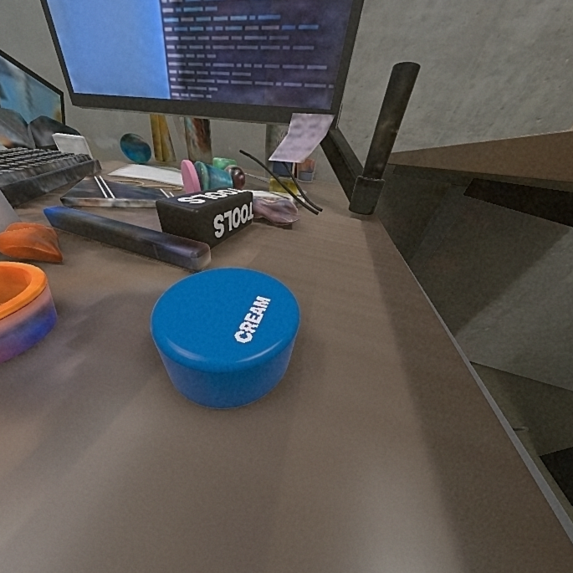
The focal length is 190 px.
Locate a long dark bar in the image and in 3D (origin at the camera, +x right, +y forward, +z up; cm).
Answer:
(160,241), at (-9.9, 14.4, 3.3)

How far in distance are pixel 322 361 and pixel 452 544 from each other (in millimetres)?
66

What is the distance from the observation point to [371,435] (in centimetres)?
7.6

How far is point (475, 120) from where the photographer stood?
2.153 ft

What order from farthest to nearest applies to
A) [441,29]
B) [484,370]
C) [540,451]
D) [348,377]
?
[484,370]
[540,451]
[441,29]
[348,377]

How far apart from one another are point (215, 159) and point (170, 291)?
450mm

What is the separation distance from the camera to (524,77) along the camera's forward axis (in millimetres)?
595

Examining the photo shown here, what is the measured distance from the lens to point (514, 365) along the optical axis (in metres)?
1.077

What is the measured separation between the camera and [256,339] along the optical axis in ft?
0.213

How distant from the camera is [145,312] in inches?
4.26

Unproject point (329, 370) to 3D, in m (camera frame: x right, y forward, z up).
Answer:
(0.021, 0.097, -0.044)

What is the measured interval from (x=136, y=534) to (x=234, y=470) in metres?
0.027

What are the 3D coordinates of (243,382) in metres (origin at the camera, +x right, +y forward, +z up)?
(-0.016, 0.063, -0.034)

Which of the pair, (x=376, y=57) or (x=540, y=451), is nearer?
(x=376, y=57)

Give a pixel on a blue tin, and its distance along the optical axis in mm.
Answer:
[211,324], 67 mm

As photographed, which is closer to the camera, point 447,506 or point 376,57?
point 447,506

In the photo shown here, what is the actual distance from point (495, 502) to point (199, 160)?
0.957 metres

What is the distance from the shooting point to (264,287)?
0.298 feet

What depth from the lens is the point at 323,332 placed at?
11.8 centimetres

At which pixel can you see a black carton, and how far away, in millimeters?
(216, 227), 176 millimeters
